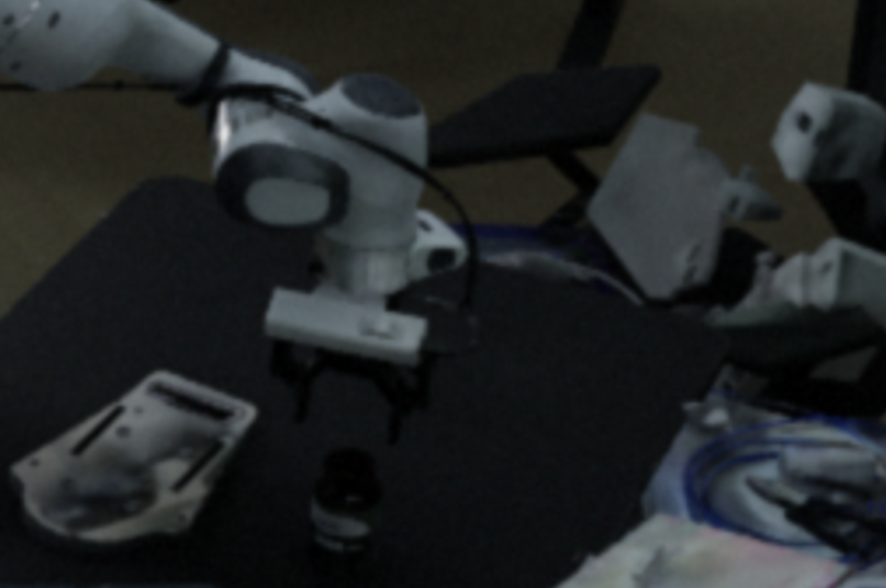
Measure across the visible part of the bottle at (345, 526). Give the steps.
Physical size: about 12.3 cm
Edge pixels: (341, 580), (351, 448)
Apparent size = sqrt((351 - 341)^2 + (580 - 448)^2) = 132 px
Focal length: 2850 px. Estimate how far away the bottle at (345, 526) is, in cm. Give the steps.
Depth = focal length * physical size / apparent size = 2850 * 12.3 / 132 = 265.6 cm
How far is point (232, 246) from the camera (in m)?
3.095
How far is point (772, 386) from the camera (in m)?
3.202
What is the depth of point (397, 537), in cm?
268.6
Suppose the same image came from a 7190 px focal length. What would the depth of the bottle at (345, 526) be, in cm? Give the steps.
Depth = focal length * physical size / apparent size = 7190 * 12.3 / 132 = 670.0 cm
